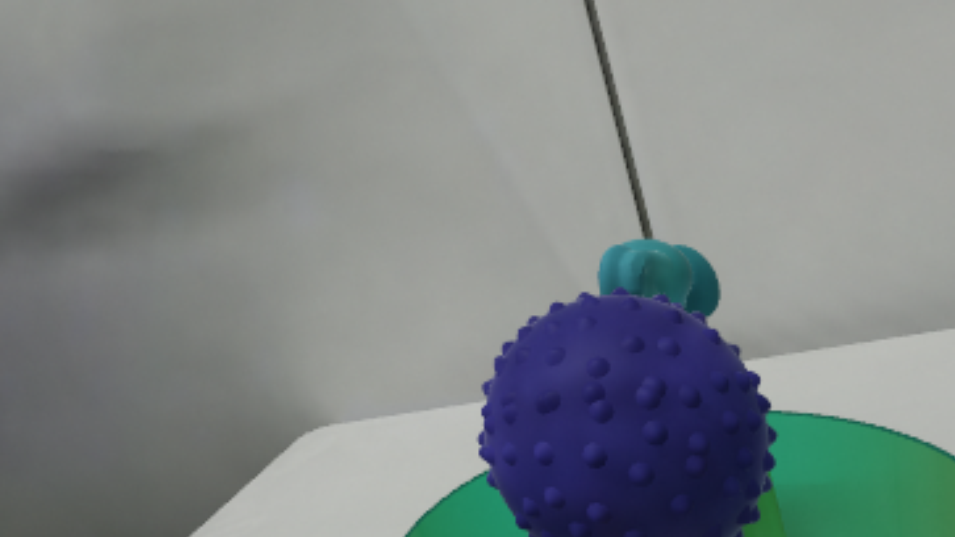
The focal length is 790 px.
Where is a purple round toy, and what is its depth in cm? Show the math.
Pixel: (598, 380)
Opposite edges: (514, 515), (741, 359)
Size in pixels = √((741 - 514)² + (515 - 359)²) = 275 px
True size ≈ 7.7 cm
Distance from the camera = focal length · true size / size in pixels = 790 · 7.7 / 275 = 22.1 cm
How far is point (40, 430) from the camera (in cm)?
78.7
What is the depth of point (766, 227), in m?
0.552
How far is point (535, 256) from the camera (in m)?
0.606
